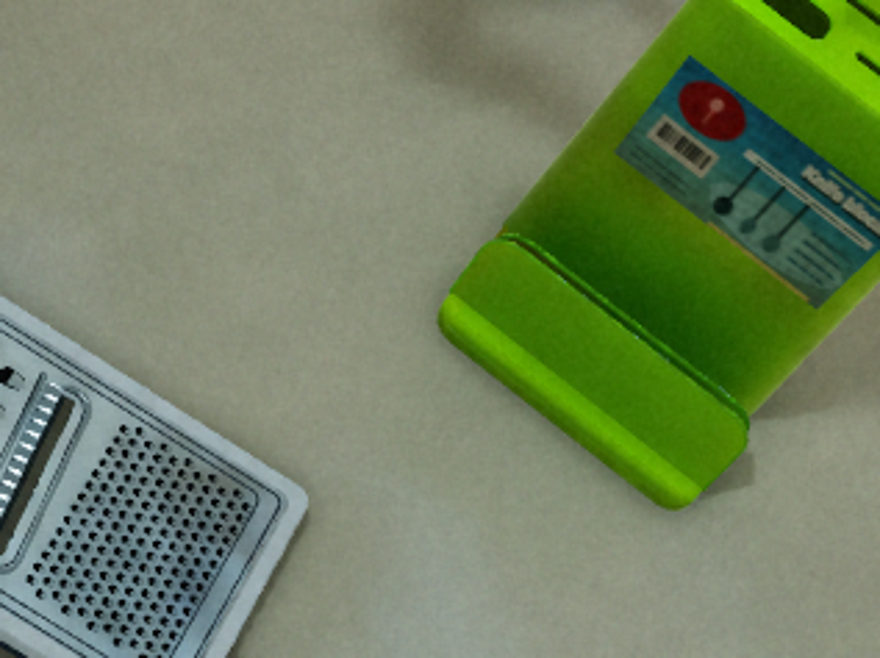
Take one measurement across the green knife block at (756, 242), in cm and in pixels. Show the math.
Actual span ~ 12.5 cm
Edges: (597, 110), (844, 316)
Apparent span = sqrt((844 - 597)**2 + (316 - 110)**2) = 322 px
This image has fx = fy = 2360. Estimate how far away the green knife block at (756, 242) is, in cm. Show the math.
Depth = focal length * actual span / apparent span = 2360 * 12.5 / 322 = 91.6 cm
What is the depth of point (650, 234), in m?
0.941
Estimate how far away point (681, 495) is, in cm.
96.0
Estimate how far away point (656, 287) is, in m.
0.961
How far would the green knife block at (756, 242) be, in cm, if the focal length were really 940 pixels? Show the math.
Depth = focal length * actual span / apparent span = 940 * 12.5 / 322 = 36.5 cm
